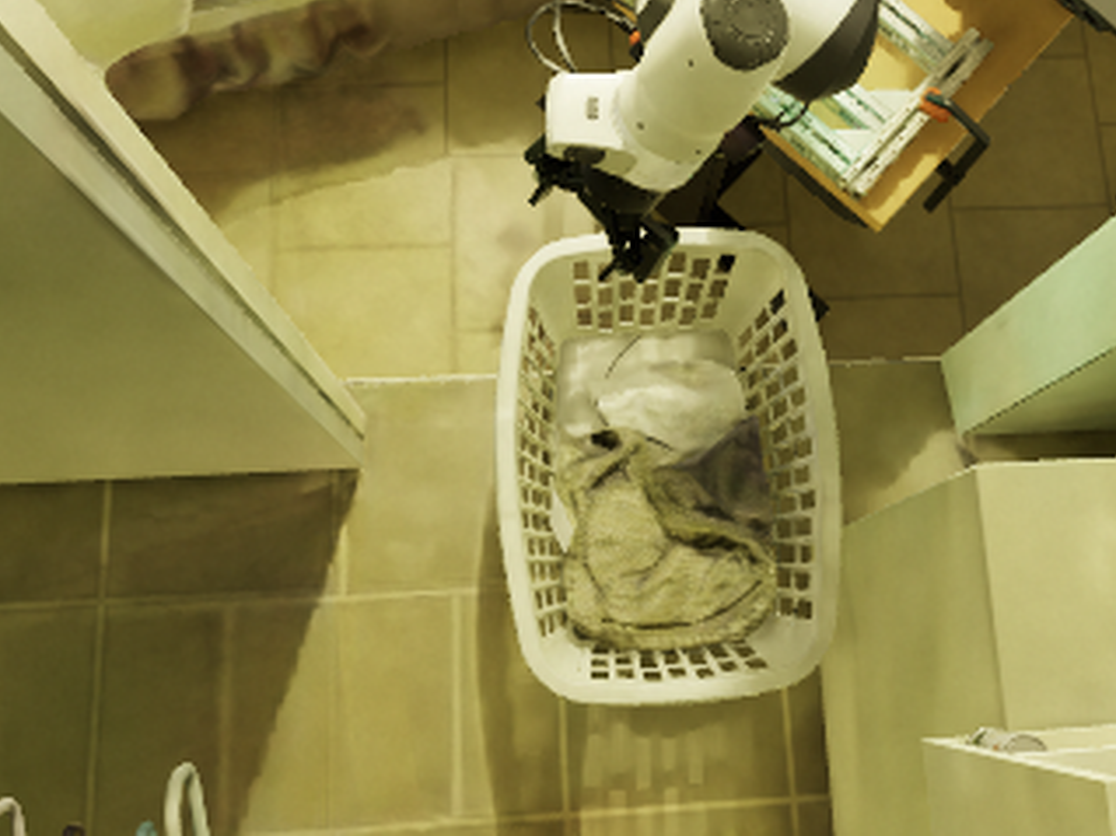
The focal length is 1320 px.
Q: Determine whether the towel is narrower than 0.17 m. Return a boolean.
A: false
Q: Which one is less deep in the scene, the towel or the clothes hangers at (197, 795)?
A: It's the clothes hangers.
Q: Between the clothes hangers at (197, 795) and the white cloth at (694, 404), what's the distance?
A: It's about 1.12 m.
